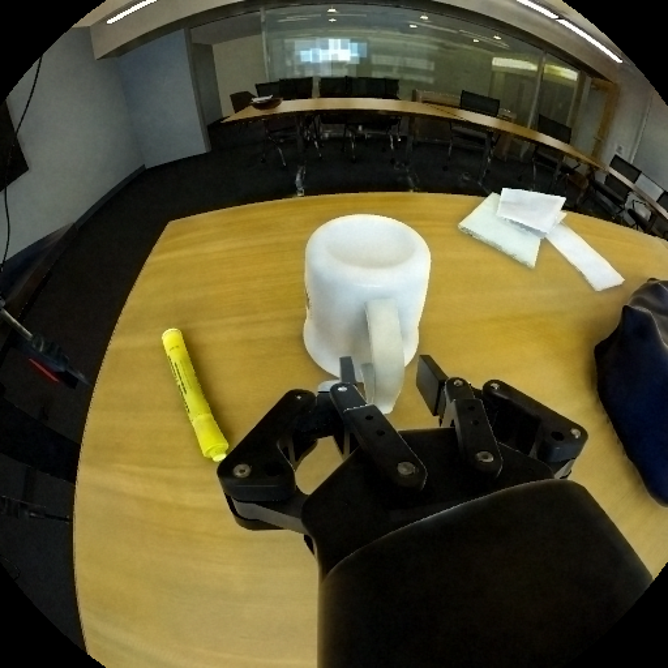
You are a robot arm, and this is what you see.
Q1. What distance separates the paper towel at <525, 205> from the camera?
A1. That's 34.2 centimetres.

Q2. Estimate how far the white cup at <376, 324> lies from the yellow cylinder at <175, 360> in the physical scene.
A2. It comes to 15.7 centimetres.

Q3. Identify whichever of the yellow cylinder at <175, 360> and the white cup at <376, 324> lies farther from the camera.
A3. The yellow cylinder is further away.

